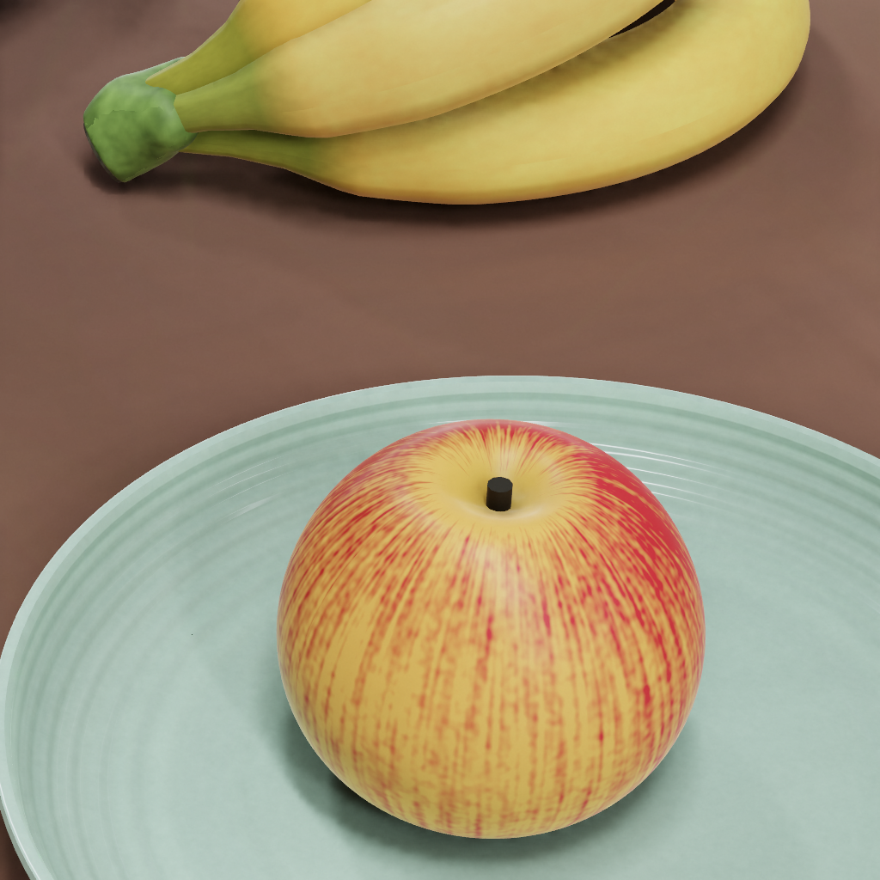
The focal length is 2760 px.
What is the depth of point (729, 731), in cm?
50.5
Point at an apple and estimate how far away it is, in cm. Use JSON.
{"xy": [481, 605], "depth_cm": 44.3}
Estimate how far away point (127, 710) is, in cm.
50.0
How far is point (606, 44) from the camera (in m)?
0.662
